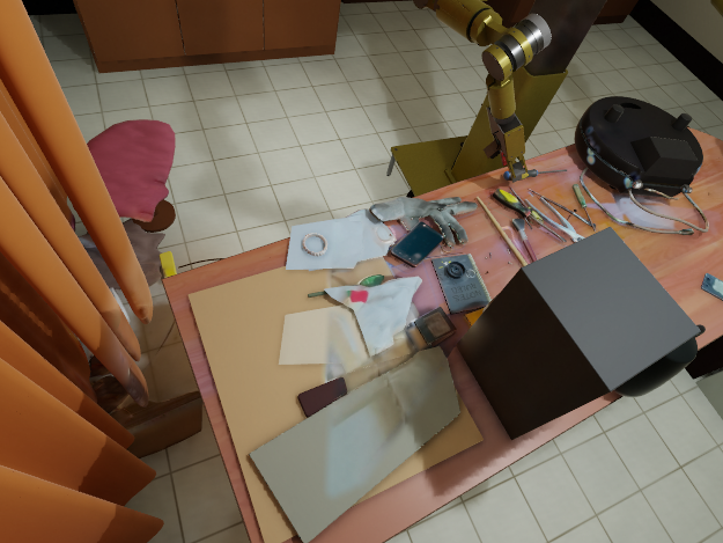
Prompt: Judging from the image, how far is the dark grey speaker near column 596, row 298 from the tan drawing board near column 259, row 310? Reply in plain English.
Response: roughly 56.0 cm

Prompt: What's the camera's distance to the dark grey speaker near column 596, row 298? Reply in plain English.
Response: Close to 63.8 cm.

Prompt: camera to the cream paper sheet near column 300, row 334 distance pls
Reply in plain English.
Response: Estimated at 83.7 cm.

Prompt: Looking at this photo, what's the depth of the tan drawing board near column 259, row 310? Reply in plain English.
Response: The camera is 85.0 cm from the tan drawing board near column 259, row 310.

Prompt: distance from camera to the bulky black rounded appliance near column 622, row 130? Reply in plain English.
Response: The bulky black rounded appliance near column 622, row 130 sits about 117.6 cm away.

